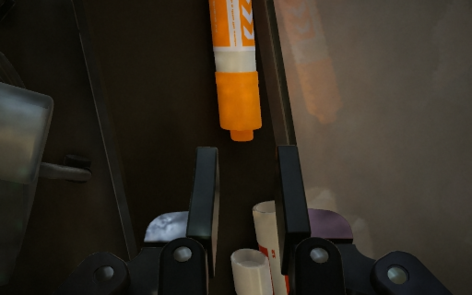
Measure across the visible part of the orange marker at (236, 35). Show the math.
Actual size ≈ 1.8 cm
Edges: (212, 37), (253, 34)
Apparent size = √((253 - 212)² + (37 - 34)²) = 41 px
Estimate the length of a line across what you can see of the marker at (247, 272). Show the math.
Actual size ≈ 1.7 cm
Edges: (233, 274), (269, 270)
Apparent size = √((269 - 233)² + (274 - 270)²) = 36 px
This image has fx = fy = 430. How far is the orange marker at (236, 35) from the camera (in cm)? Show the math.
Depth = focal length × actual size / apparent size = 430 × 1.8 / 41 = 18.9 cm
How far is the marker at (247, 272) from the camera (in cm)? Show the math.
Depth = focal length × actual size / apparent size = 430 × 1.7 / 36 = 20.3 cm
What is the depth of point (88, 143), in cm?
102.0
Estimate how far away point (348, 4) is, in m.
0.141
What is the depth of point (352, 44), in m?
0.143
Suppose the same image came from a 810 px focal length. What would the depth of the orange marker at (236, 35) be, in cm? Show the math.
Depth = focal length × actual size / apparent size = 810 × 1.8 / 41 = 35.6 cm
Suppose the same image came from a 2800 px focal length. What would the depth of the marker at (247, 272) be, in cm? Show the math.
Depth = focal length × actual size / apparent size = 2800 × 1.7 / 36 = 132.2 cm
